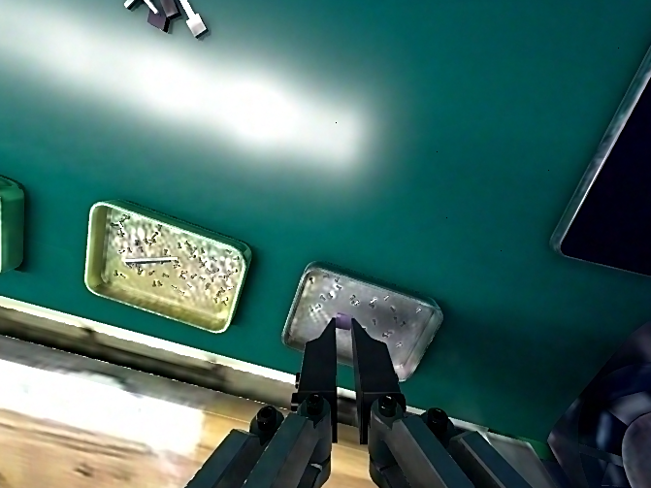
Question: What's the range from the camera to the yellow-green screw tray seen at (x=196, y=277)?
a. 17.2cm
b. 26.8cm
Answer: a.

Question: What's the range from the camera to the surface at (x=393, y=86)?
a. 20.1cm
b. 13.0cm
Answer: b.

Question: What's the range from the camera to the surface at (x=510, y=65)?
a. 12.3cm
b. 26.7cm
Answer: a.

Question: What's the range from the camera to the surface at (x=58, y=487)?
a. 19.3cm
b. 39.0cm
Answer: a.

